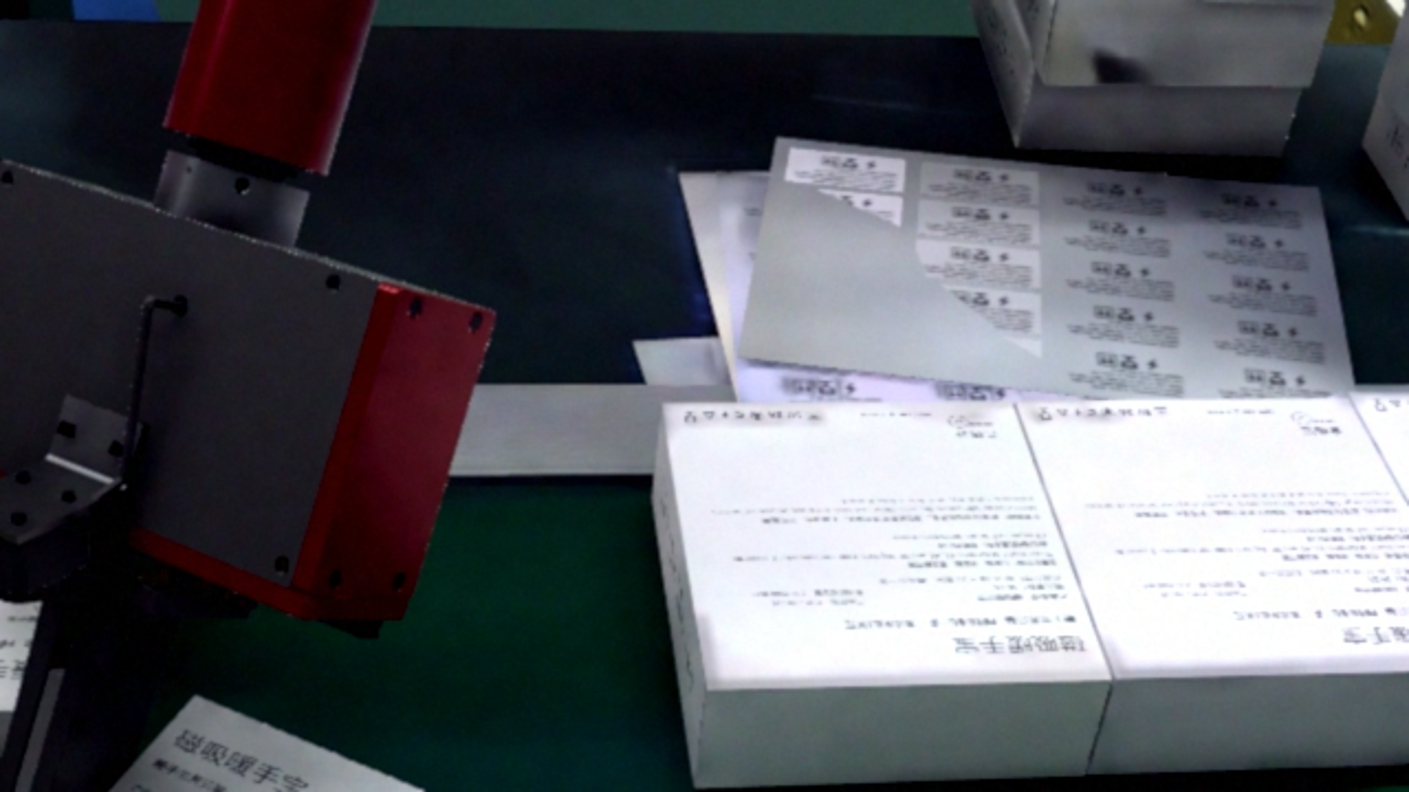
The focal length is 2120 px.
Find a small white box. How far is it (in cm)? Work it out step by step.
Position in the image: (811, 610)
Edges: (667, 596), (1076, 583)
Apparent size = sqrt((1076 - 667)**2 + (596 - 583)**2) = 409 px
Physical size ~ 12.7 cm
Distance from the camera = focal length * physical size / apparent size = 2120 * 12.7 / 409 = 65.8 cm
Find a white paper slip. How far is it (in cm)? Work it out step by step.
Position in the image: (1029, 183)
Edges: (920, 178), (1038, 188)
Apparent size = sqrt((1038 - 920)**2 + (188 - 178)**2) = 118 px
Physical size ~ 5.1 cm
Distance from the camera = focal length * physical size / apparent size = 2120 * 5.1 / 118 = 91.6 cm
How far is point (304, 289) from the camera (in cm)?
51.2
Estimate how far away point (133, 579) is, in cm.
53.1
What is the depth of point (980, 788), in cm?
64.2
